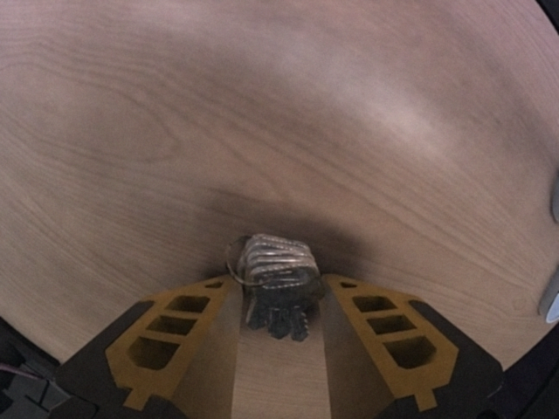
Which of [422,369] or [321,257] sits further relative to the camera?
[321,257]

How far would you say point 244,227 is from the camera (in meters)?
0.080

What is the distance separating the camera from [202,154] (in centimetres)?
6.9

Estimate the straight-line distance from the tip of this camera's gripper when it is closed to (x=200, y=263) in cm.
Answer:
3.2

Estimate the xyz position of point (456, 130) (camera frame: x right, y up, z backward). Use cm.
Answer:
(5.7, 2.6, -6.4)

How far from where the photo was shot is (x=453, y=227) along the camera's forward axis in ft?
0.267

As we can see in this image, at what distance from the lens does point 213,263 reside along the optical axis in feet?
0.288

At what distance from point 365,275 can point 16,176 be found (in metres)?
0.164

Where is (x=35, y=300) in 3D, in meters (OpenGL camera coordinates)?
(-0.185, -0.069, -0.114)

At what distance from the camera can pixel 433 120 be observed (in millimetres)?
63

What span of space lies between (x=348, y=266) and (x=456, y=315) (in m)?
0.091

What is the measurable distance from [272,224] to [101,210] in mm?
65

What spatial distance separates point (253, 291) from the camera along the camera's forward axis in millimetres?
80

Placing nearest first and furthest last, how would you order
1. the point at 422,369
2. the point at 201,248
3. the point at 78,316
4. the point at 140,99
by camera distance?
the point at 422,369, the point at 140,99, the point at 201,248, the point at 78,316

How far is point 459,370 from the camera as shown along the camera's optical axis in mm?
31

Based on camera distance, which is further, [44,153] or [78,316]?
[78,316]

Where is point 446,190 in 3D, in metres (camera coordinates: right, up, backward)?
(0.059, 0.007, -0.074)

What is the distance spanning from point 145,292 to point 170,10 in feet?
0.358

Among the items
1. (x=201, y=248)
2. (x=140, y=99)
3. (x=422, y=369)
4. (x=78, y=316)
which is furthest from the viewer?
(x=78, y=316)

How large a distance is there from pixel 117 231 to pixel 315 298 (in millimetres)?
78

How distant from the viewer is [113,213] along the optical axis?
78 millimetres

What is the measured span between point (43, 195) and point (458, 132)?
16.2 centimetres

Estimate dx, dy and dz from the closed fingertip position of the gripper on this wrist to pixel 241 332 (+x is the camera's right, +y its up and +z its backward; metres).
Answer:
(-0.019, -0.030, -0.017)

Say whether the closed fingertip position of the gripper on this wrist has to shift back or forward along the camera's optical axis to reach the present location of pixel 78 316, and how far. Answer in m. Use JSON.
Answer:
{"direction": "forward", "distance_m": 0.022}

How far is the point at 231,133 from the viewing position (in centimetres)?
6.6

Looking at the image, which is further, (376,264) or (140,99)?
(376,264)

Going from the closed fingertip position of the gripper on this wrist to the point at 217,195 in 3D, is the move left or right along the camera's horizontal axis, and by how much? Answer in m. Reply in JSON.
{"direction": "left", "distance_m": 0.020}
